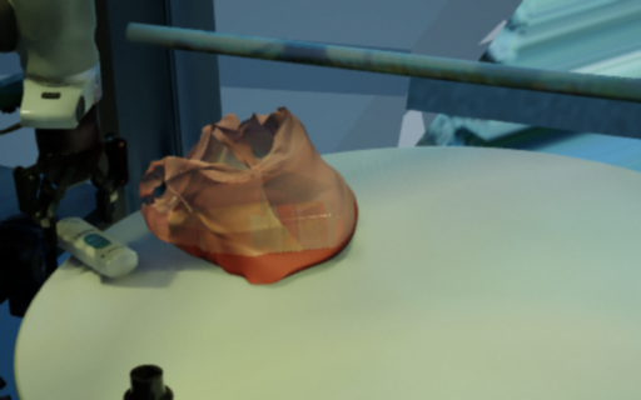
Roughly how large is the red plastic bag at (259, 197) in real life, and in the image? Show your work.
True size ≈ 19.4 cm
Opposite edges: (181, 249), (321, 157)
Size in the image = √((321 - 181)² + (249 - 157)²) = 168 px
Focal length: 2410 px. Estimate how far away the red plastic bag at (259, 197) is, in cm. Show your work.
Depth = focal length × true size / size in the image = 2410 × 19.4 / 168 = 278.3 cm
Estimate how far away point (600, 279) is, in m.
2.720
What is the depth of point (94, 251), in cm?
276.8
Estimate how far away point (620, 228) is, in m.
2.829
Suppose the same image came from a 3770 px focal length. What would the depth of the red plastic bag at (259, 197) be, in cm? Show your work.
Depth = focal length × true size / size in the image = 3770 × 19.4 / 168 = 435.3 cm
